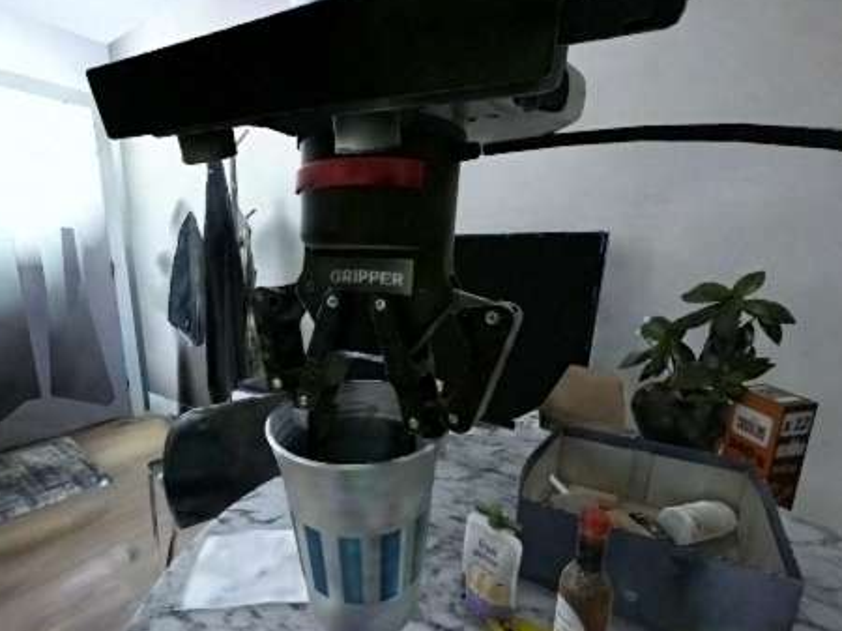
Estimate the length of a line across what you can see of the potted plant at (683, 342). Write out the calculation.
Actual size: about 25.0 cm
Edges: (645, 318), (743, 381)
Size in the image = sqrt((743 - 645)^2 + (381 - 318)^2) = 117 px
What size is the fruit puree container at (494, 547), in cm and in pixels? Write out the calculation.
Actual size: about 10.3 cm
Edges: (485, 615), (494, 530)
Size in the image = sqrt((494 - 485)^2 + (615 - 530)^2) = 85 px
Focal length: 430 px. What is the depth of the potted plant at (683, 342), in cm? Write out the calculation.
Distance = focal length * actual size / size in the image = 430 * 25.0 / 117 = 91.9 cm
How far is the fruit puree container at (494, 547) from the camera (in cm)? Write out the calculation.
Distance = focal length * actual size / size in the image = 430 * 10.3 / 85 = 52.1 cm
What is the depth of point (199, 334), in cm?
206.2
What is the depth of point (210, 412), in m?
1.072
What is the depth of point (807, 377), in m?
1.088
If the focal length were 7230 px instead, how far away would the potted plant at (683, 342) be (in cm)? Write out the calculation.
Distance = focal length * actual size / size in the image = 7230 * 25.0 / 117 = 1544.9 cm
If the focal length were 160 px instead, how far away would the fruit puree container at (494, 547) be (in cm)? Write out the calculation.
Distance = focal length * actual size / size in the image = 160 * 10.3 / 85 = 19.4 cm
